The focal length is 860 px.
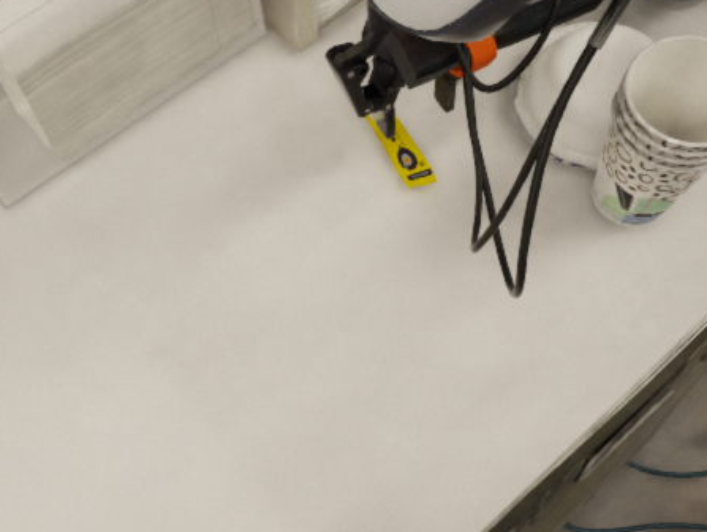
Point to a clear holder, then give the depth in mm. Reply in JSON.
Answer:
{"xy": [29, 135], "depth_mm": 717}

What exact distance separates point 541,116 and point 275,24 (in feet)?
0.875

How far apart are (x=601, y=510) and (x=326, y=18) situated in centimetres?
100.5

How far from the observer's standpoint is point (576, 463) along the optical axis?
69.6cm

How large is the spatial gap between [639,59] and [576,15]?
0.280ft

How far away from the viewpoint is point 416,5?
0.415 meters

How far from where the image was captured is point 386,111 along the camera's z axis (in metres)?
0.682

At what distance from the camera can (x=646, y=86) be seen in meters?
0.660

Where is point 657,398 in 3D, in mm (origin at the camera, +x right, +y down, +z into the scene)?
(255, 113, 754)

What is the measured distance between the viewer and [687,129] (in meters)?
0.687

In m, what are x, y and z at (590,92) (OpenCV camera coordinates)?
(0.194, -0.142, 0.738)

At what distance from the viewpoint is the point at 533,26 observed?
540 mm

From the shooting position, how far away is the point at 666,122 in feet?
2.282

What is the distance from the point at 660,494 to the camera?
1.476 meters
